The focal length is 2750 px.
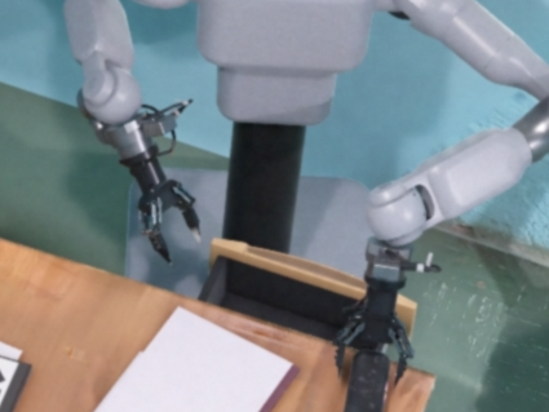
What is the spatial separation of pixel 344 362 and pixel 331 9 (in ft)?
1.905

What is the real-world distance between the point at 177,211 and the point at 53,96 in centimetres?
61.5

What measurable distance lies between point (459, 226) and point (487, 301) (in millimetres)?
182

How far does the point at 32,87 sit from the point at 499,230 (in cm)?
103.7

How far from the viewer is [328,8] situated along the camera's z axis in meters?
4.494

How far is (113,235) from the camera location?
560.3 centimetres

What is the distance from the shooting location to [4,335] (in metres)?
4.527

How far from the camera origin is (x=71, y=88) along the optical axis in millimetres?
5782

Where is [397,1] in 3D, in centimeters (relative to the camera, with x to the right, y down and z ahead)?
(20.1, -33.5, 452.8)

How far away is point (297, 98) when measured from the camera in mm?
4696

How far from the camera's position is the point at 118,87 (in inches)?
180.68

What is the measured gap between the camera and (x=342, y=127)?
5.557 metres

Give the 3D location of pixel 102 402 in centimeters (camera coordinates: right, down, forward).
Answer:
(-27.8, 31.8, 444.9)

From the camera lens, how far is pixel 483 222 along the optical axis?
221.12 inches
